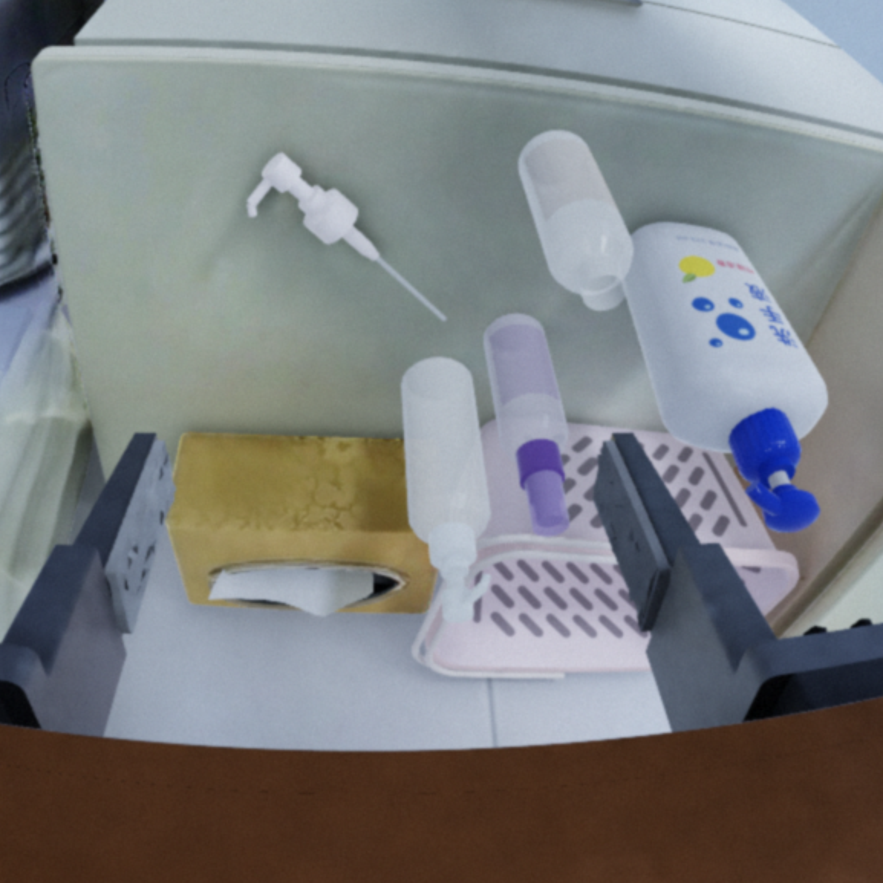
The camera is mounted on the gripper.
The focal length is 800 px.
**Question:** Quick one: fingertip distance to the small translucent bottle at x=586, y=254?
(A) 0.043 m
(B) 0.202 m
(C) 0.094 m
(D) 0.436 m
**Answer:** B

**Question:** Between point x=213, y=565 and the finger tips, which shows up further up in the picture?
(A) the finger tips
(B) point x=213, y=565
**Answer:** A

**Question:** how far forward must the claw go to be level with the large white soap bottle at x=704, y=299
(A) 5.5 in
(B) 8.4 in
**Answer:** B

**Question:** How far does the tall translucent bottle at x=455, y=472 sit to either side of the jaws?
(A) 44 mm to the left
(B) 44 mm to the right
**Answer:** B

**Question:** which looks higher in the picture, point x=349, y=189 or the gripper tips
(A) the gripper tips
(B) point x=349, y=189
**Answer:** B

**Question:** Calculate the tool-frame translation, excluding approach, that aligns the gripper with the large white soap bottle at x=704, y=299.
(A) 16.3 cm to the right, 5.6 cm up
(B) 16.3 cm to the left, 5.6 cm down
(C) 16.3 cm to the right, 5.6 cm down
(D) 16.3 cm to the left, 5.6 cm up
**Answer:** C

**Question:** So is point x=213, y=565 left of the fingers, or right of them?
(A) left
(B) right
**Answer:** A

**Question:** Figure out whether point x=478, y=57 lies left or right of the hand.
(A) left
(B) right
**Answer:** B

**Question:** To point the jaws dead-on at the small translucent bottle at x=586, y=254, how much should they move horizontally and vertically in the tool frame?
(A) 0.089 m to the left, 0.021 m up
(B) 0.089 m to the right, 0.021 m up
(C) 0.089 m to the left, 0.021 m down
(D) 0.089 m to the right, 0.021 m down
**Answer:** D

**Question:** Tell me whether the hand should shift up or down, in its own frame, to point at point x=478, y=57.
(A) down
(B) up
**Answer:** B

